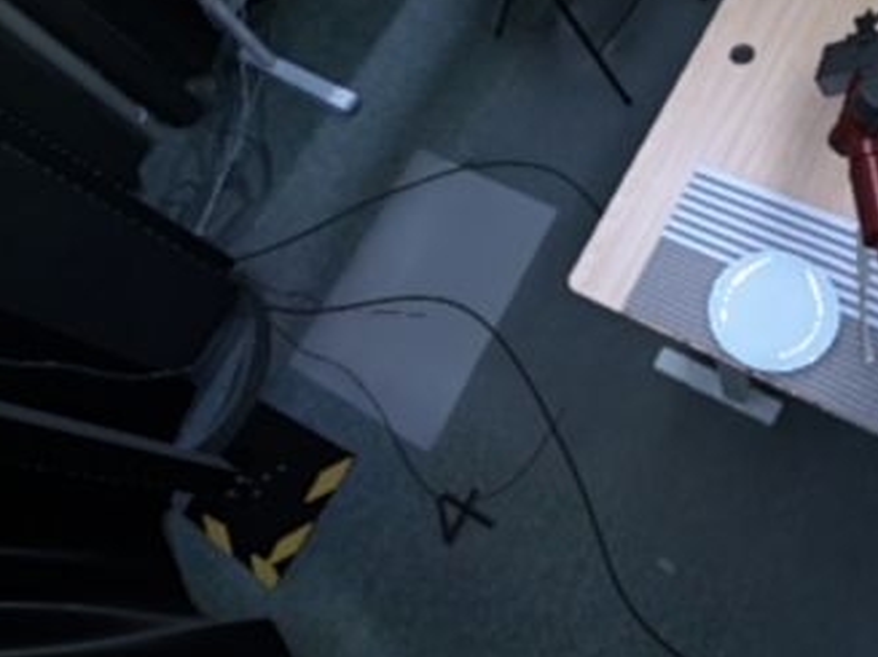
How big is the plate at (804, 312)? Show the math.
Actual span ~ 20.1 cm
Edges: (709, 311), (839, 311)
Span in the image = 839 - 709 = 130 px
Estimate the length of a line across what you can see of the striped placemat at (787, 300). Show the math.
Actual span ~ 29.9 cm
Edges: (753, 372), (829, 215)
Span in the image = sqrt((829 - 753)**2 + (372 - 215)**2) = 174 px
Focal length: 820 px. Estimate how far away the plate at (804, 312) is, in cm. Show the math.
Distance from the camera = focal length * actual span / span in the image = 820 * 20.1 / 130 = 126.8 cm
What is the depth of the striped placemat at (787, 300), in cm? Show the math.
Distance from the camera = focal length * actual span / span in the image = 820 * 29.9 / 174 = 140.9 cm
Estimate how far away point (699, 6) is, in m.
2.400
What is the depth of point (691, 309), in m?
1.375
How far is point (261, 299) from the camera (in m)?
2.344
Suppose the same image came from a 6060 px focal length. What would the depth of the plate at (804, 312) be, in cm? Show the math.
Distance from the camera = focal length * actual span / span in the image = 6060 * 20.1 / 130 = 937.0 cm
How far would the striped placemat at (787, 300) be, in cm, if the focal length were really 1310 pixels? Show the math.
Distance from the camera = focal length * actual span / span in the image = 1310 * 29.9 / 174 = 225.1 cm
